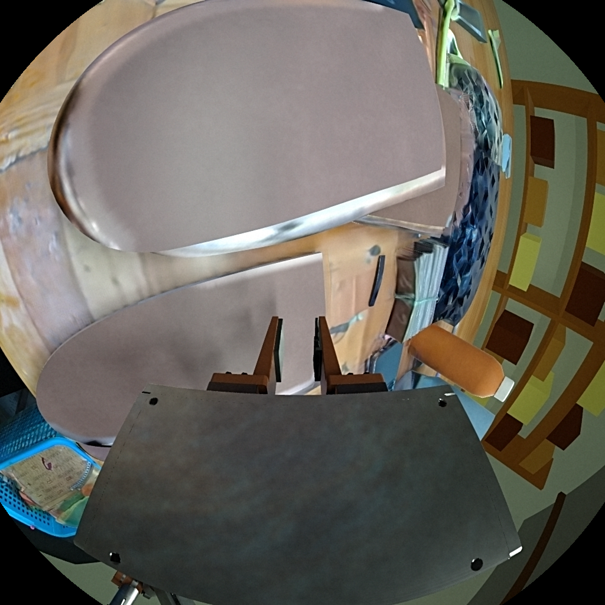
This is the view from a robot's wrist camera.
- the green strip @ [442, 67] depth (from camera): 20.1 centimeters
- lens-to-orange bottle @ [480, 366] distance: 32.6 centimeters
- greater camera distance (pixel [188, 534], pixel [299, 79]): Pixel [299, 79]
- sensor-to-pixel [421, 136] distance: 16.5 centimeters
